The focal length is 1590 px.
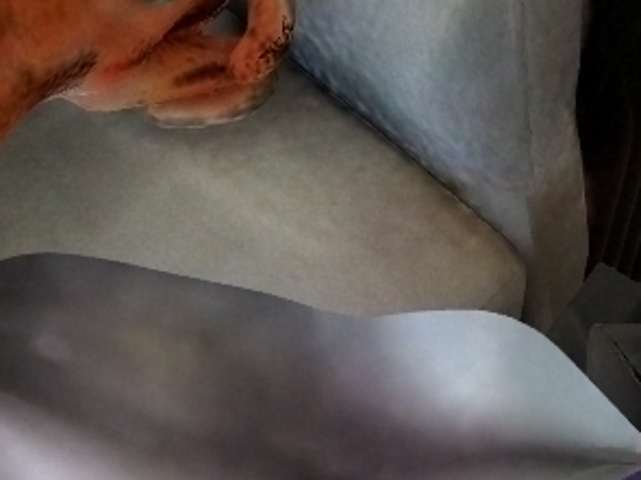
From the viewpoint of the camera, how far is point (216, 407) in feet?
0.39

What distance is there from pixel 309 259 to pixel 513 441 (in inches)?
38.86

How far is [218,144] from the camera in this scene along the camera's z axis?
1.14m

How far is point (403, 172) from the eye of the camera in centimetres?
114.3

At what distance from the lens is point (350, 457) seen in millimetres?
119

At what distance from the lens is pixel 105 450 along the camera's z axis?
11.9cm

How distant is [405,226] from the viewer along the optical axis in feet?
3.68

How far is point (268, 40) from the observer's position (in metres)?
1.06

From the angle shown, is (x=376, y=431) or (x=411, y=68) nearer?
(x=376, y=431)

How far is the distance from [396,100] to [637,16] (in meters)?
0.18

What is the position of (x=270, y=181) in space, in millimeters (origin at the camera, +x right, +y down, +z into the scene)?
(-36, -42, 1130)

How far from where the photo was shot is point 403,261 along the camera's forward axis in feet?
3.64

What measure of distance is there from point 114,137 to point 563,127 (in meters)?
0.32

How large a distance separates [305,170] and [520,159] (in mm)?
160

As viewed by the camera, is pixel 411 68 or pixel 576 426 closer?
pixel 576 426

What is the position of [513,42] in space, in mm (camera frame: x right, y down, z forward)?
(125, -128, 1035)

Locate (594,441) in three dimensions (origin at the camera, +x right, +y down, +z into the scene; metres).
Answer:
(0.020, 0.015, 0.117)

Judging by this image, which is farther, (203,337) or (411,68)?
(411,68)

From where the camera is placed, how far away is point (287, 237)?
111.1cm
